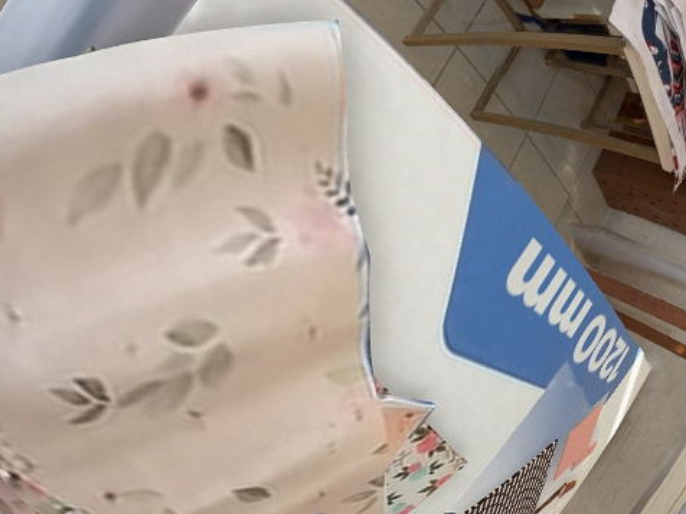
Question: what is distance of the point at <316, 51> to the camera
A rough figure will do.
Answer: 9 cm

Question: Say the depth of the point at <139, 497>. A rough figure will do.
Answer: 10 cm

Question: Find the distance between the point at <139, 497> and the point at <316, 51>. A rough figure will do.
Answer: 12 cm

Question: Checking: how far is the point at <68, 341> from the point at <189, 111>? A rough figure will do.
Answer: 5 cm

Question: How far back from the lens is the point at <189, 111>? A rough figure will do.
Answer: 8 cm

